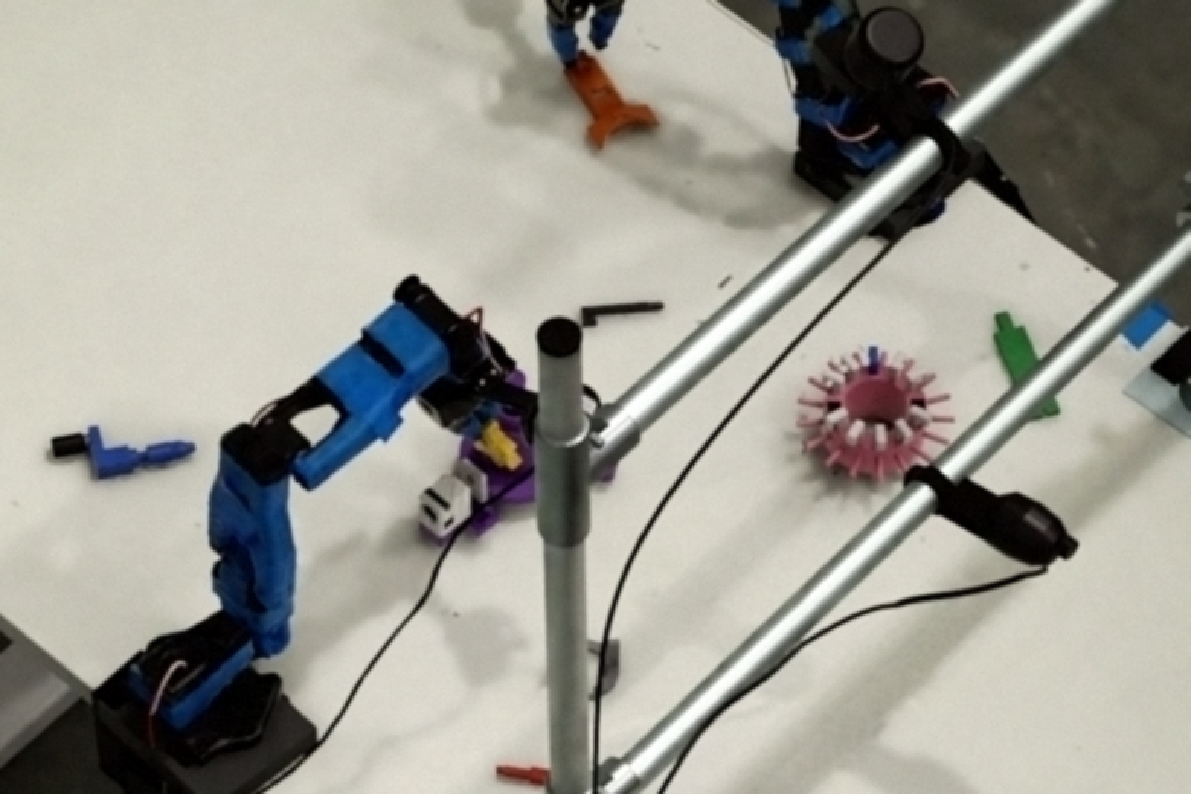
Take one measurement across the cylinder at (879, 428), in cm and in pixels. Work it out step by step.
Real span ~ 9.1 cm
Opposite edges: (852, 355), (897, 473)
Span in pixels = sqrt((897 - 852)**2 + (473 - 355)**2) = 126 px
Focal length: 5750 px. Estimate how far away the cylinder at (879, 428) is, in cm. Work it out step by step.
Depth = focal length * real span / span in pixels = 5750 * 9.1 / 126 = 415.3 cm
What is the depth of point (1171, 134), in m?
5.241
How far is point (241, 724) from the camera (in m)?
3.996
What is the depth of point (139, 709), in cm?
401.6
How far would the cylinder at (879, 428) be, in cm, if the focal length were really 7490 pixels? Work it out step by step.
Depth = focal length * real span / span in pixels = 7490 * 9.1 / 126 = 540.9 cm
